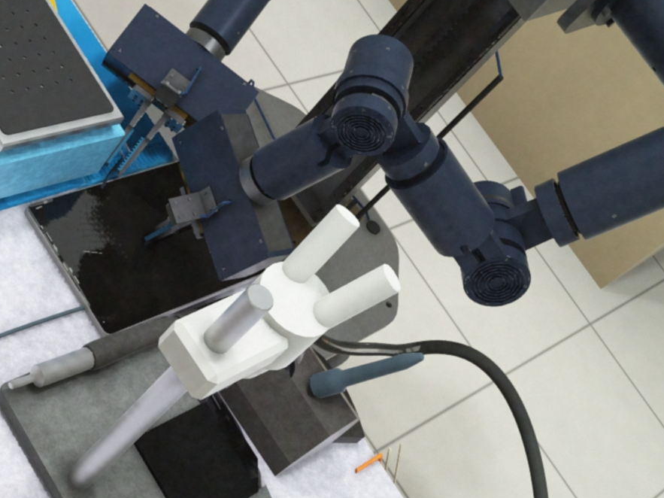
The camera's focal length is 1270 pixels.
A straight line from the hot air gun seen at <38, 375> to the white grey stand seen at <197, 486> would be 0.2 m long.
The depth of the hot air gun seen at <38, 375> is 1.2 m.
Depth-wise, the point at <487, 74> exceeds the thin blue-grey rod seen at <65, 312> by 2.0 m.
Seen from the camera, the white grey stand seen at <197, 486> lies at a depth of 1.2 m.
Between the point at <25, 199> and the point at <259, 351>, the one closer to the camera is the point at <259, 351>.
The point at <185, 34> lies at roughly 1.4 m from the camera.
